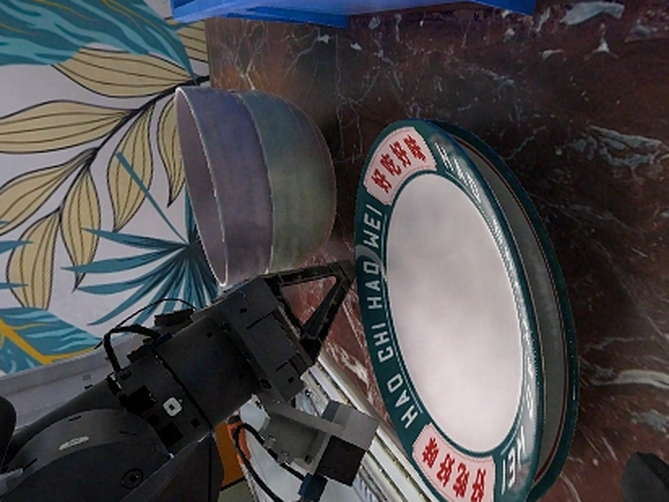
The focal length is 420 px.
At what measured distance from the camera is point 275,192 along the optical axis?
29.6 cm

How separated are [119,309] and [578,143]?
85.6 centimetres

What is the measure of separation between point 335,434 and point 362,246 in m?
0.13

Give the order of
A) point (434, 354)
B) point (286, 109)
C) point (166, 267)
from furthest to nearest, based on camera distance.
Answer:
point (166, 267) > point (286, 109) > point (434, 354)

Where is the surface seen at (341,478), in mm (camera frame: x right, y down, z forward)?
(7, 146, 269)

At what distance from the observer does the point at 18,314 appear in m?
0.78

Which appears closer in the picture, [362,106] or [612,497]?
[612,497]

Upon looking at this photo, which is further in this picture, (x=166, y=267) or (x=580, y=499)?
(x=166, y=267)

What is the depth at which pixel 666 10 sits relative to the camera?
12.1cm

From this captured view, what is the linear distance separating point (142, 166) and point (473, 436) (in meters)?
0.73

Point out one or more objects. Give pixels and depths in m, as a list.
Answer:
- green bowl (307, 207): 0.310 m
- white plate (421, 241): 0.236 m
- purple bowl (231, 151): 0.285 m

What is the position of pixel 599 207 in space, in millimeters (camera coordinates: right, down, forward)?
(108, -18, 152)

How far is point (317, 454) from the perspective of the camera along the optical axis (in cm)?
26.5

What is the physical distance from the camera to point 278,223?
0.997ft

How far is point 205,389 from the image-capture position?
235 mm

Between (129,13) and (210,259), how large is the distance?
506 mm

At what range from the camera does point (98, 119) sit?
728mm

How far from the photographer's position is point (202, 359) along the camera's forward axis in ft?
0.78
